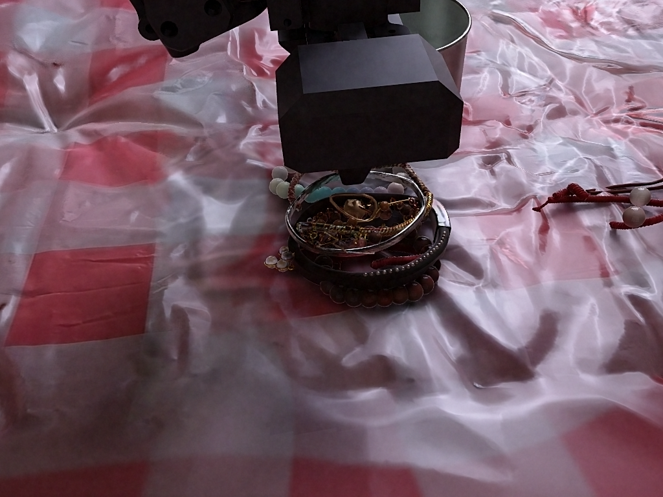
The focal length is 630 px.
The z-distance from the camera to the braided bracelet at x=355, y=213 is 32 cm.
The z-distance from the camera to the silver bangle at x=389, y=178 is 34 cm.
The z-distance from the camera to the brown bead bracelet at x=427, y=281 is 29 cm.
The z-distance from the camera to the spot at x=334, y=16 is 25 cm.
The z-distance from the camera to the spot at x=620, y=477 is 23 cm.
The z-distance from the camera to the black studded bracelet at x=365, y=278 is 28 cm.
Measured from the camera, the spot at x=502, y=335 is 28 cm away.
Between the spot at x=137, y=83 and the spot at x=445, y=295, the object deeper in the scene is the spot at x=137, y=83.
